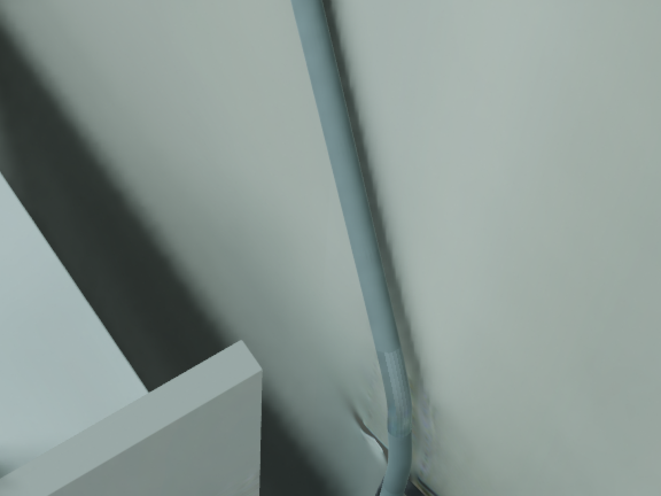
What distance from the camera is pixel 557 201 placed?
1.081 feet

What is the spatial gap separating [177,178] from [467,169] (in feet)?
0.856

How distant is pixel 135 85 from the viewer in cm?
58.9

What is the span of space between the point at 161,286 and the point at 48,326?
0.186m

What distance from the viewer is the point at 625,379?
0.344 meters

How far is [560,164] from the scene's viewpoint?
320 mm

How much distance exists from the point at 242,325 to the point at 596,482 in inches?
10.49

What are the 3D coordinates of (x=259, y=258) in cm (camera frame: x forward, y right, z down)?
(55.8, -2.6, 0.4)

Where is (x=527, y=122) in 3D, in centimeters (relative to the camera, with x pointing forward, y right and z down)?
(32.3, 4.2, -2.7)

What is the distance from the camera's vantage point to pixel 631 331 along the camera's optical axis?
12.96 inches

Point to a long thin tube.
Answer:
[329,83]

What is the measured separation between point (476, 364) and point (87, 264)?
0.497 metres

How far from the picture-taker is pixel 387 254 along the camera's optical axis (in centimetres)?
43.9

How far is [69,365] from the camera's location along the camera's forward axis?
0.543 metres

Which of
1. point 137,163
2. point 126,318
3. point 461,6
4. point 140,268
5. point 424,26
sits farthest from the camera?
point 126,318

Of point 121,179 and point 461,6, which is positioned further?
point 121,179

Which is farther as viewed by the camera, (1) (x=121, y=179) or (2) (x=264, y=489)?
(2) (x=264, y=489)

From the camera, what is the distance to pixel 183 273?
680mm
